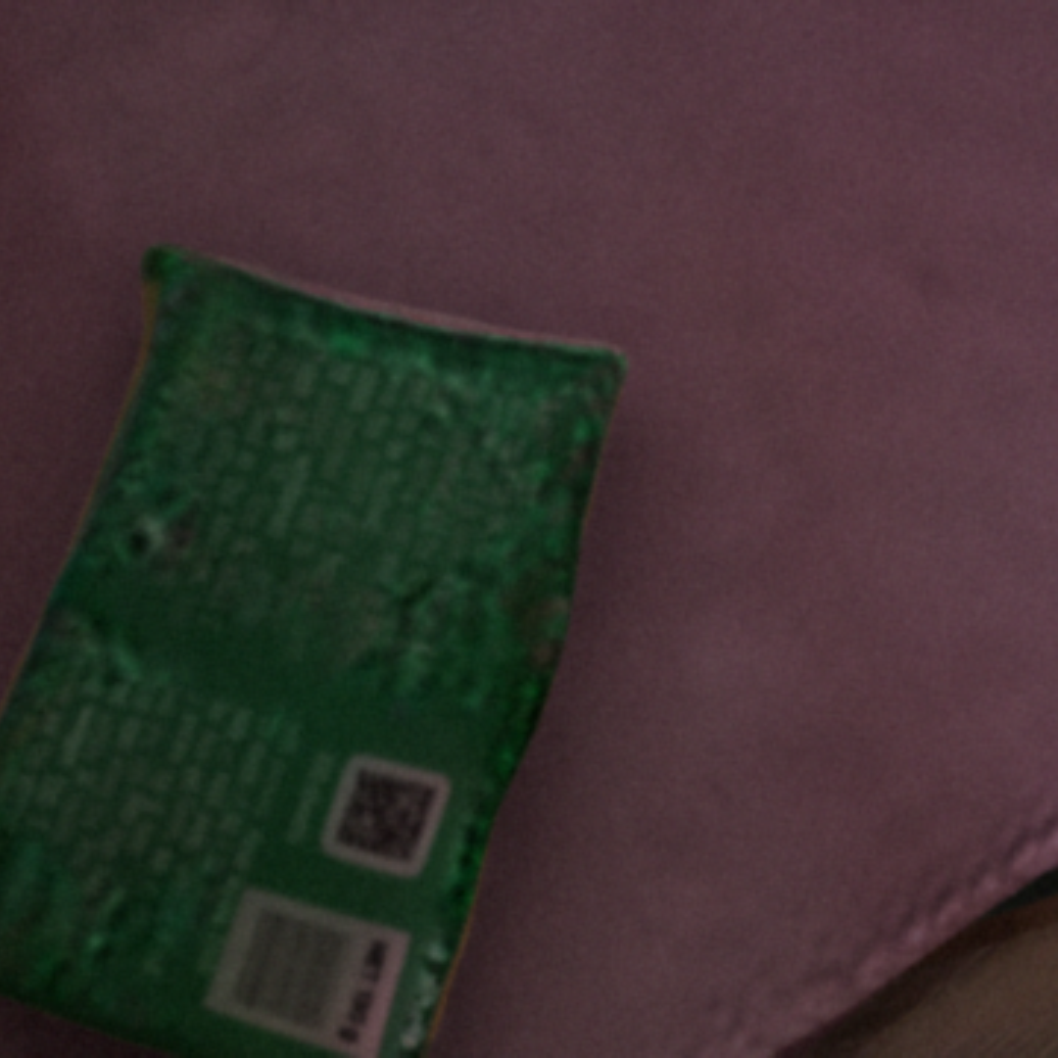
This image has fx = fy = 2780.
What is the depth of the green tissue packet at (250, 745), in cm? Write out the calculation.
Physical span ≈ 13.8 cm
Endpoints: (148, 1049), (398, 306)
Apparent span = √((398 - 148)² + (1049 - 306)²) = 784 px
Distance from the camera = focal length × physical span / apparent span = 2780 × 13.8 / 784 = 48.9 cm
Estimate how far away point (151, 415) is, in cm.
49.0
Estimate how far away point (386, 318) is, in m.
0.506
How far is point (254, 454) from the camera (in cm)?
49.0
